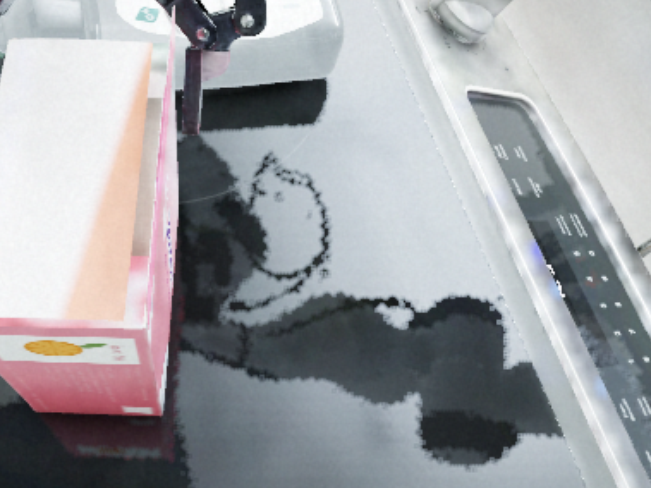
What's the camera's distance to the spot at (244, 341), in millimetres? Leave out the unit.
406

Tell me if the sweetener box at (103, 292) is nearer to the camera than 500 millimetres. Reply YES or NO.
YES

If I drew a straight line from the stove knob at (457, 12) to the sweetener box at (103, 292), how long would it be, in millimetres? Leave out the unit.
363

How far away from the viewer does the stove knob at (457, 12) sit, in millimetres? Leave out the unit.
520

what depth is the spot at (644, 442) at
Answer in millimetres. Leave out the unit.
446

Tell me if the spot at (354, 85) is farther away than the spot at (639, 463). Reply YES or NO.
YES

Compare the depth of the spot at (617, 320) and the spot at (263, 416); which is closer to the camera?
spot at (263, 416)

